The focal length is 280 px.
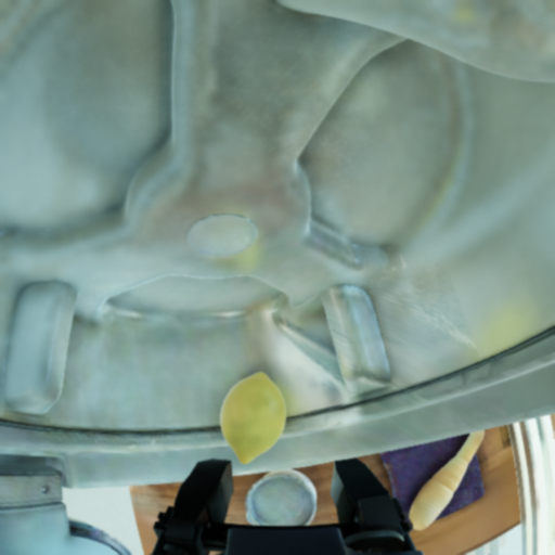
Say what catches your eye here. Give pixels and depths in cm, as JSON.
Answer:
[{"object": "beige tapered cylinder", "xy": [422, 507], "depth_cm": 16.6}, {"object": "yellow lemon", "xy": [249, 422], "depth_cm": 14.1}]

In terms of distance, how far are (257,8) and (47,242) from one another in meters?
0.124

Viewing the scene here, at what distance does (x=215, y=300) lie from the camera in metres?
0.195

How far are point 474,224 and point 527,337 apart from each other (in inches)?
2.20

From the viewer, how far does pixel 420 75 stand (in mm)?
70

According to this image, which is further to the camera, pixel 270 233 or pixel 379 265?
pixel 379 265

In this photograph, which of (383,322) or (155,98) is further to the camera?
(383,322)

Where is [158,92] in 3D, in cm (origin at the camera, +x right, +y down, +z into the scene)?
(-3.6, -5.6, 6.7)

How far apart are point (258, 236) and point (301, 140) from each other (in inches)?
1.89

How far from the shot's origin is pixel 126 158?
0.277ft

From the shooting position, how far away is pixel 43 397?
0.088 metres

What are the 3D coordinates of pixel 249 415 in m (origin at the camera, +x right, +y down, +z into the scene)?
(-0.015, 0.077, 0.143)

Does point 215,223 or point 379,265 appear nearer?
point 215,223

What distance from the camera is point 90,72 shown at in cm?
5.3

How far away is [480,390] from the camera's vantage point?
0.116m

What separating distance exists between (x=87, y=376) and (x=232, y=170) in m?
0.147

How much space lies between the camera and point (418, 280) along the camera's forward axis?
0.490 feet

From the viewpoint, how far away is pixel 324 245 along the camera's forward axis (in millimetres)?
135
